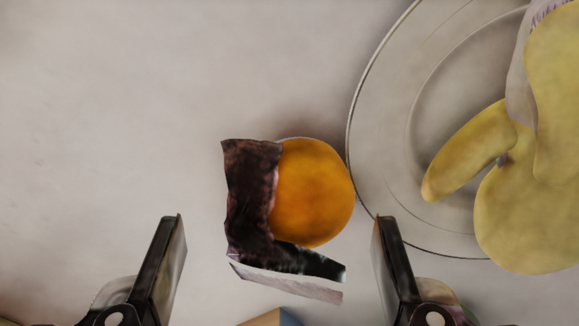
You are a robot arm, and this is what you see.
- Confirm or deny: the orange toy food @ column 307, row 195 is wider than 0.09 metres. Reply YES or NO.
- NO.
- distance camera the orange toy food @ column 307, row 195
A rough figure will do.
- Around 6 inches.
